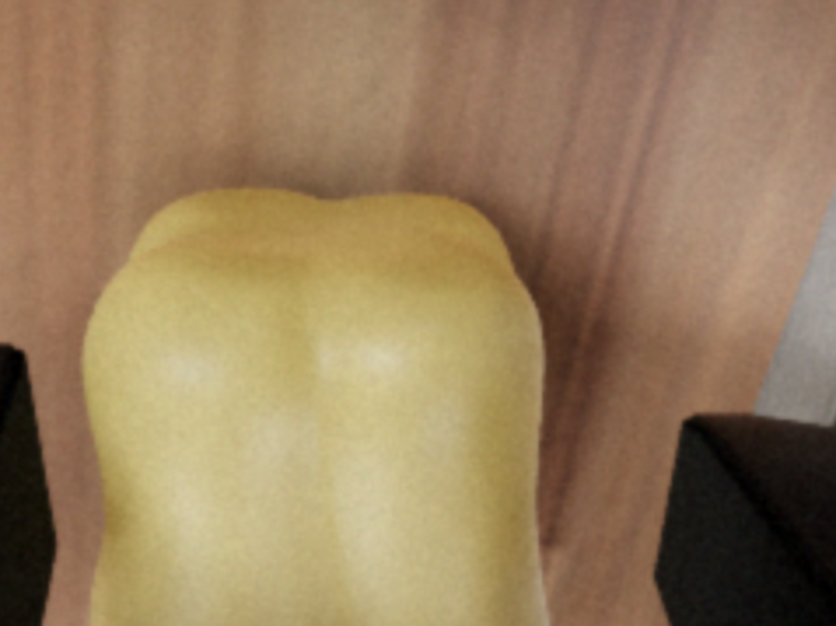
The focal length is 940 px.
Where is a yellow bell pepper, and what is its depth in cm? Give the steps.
Position in the image: (362, 606)
Edge pixels: (104, 507), (535, 507)
Size in the image = 535 - 104 = 431 px
True size ~ 3.4 cm
Depth = focal length * true size / size in the image = 940 * 3.4 / 431 = 7.4 cm
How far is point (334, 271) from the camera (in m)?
0.072
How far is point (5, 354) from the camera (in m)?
0.075
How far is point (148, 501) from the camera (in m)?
0.070
